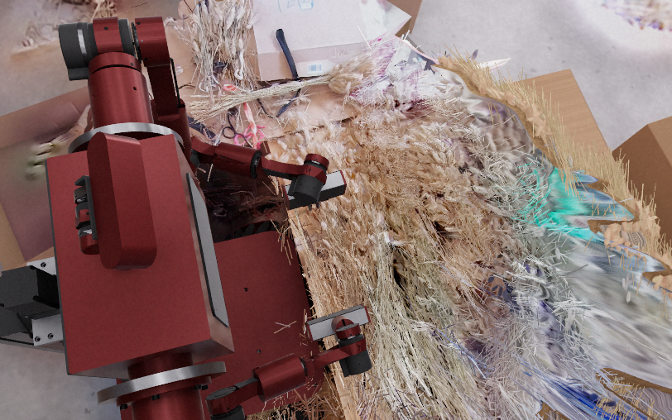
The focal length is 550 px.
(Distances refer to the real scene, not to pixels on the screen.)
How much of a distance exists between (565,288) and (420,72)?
0.787 meters

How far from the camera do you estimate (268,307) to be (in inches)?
68.36

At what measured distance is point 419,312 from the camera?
5.017 ft

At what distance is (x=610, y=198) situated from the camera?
1.413 metres

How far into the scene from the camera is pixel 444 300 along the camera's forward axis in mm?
1521

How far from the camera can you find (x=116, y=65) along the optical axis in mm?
912

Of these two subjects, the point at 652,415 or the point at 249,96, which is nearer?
the point at 652,415

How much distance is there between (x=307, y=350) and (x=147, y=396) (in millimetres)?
1001

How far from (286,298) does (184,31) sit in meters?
0.930

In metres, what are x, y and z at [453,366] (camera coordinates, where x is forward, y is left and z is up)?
(1.476, -0.314, -0.420)

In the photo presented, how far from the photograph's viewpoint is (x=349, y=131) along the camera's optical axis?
1.728 m

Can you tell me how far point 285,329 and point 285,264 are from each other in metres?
0.204

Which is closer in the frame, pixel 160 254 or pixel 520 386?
pixel 160 254

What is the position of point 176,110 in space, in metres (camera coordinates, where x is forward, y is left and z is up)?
(1.110, 0.318, 0.199)

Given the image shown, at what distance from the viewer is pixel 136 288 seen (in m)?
0.740

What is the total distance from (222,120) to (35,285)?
0.991 m

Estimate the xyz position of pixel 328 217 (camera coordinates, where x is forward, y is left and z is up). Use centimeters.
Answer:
(160.4, 2.2, -2.3)

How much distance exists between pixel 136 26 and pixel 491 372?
116.4cm

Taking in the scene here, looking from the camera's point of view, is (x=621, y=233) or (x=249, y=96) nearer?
(x=621, y=233)

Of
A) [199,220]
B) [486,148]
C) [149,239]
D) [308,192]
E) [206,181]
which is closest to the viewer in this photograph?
[149,239]

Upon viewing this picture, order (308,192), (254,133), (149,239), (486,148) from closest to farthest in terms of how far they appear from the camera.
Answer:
(149,239), (308,192), (486,148), (254,133)

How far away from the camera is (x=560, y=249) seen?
1418 mm

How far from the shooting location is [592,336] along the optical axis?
1.365 m
